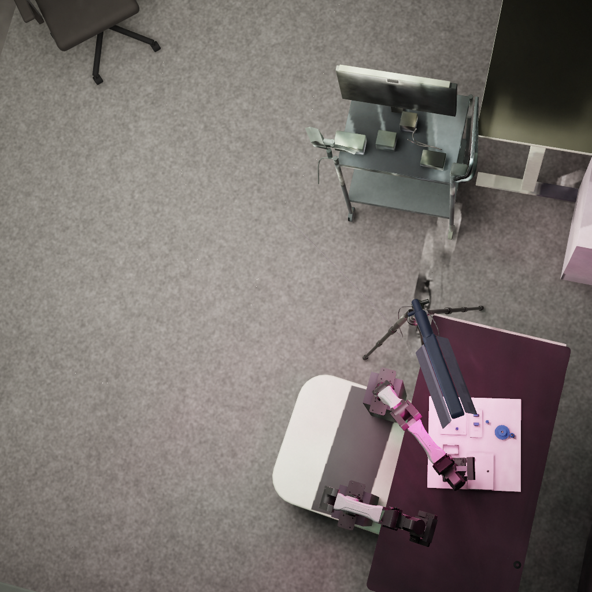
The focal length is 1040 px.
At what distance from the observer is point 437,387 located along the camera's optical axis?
3.823 meters

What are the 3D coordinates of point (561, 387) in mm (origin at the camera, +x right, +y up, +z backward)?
(1114, -383, -4365)

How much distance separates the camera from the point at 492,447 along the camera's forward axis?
4344 mm

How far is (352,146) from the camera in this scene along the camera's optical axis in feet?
15.274

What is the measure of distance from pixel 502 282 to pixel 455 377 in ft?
5.468

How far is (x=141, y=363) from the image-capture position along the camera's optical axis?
18.132ft

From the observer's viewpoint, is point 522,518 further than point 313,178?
No

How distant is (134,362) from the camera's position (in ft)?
18.158

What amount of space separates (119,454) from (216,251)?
118.6 centimetres

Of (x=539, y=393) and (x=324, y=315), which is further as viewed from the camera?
(x=324, y=315)

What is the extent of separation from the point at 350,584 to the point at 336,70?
2497 millimetres

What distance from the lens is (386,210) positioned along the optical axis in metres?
5.523

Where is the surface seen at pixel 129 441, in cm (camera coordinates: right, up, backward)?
(-87.1, -76.2, -544.6)

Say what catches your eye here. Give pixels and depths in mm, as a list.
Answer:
- cart [392,122]: 4735 mm
- light stand [436,358]: 3855 mm

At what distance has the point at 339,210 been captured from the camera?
18.241ft

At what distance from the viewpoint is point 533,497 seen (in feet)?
14.057

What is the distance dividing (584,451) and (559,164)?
1492 millimetres
